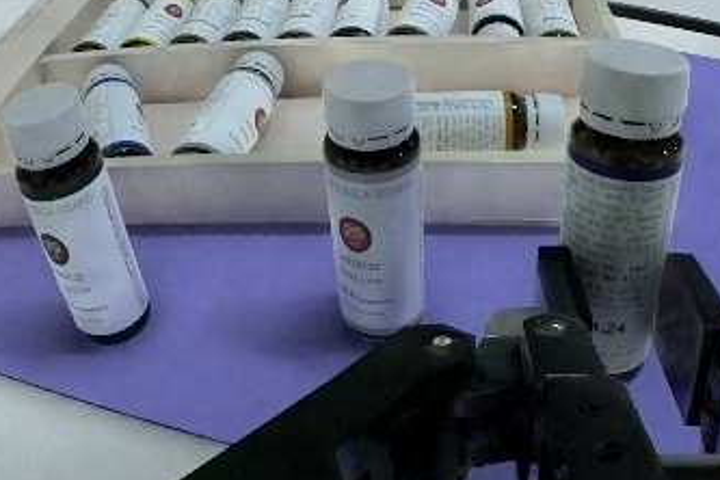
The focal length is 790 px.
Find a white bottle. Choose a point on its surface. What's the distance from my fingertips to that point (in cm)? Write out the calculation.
Where the fingertips would meet: at (611, 290), depth ≈ 17.1 cm
White bottle: at (383, 288), depth ≈ 20.6 cm
Forward = object depth - fingertip depth = 20.6 - 17.1 = 3.5 cm
Right of the fingertips ≈ -5.3 cm
Down from the fingertips ≈ -0.1 cm
Total distance = √(forward² + right² + down²) = √(3.5² + (-5.3)² + (-0.1)²) = 6.4 cm
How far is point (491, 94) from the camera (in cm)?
27.1
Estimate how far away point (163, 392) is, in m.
0.208
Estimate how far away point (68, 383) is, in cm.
21.0
